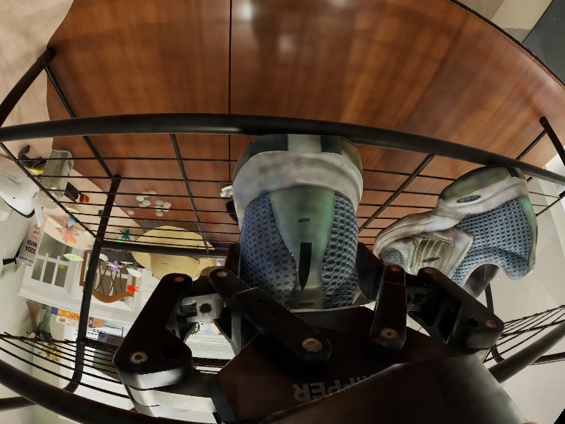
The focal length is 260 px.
For this image, is the camera closer to the point at 505,208 or not, when compared with the black metal rack at 133,422? Reply YES or NO.
NO.
Distance of the point at 128,87 from the lens in mm?
264
Which is further off, the point at 77,114 or the point at 240,274?
point at 77,114
What's the distance between the black metal rack at 133,422 and the point at 262,256 in mm?
98
What depth does the camera see the point at 258,212 at in mm?
127
Distance of the point at 262,256 from the lens in mm?
120
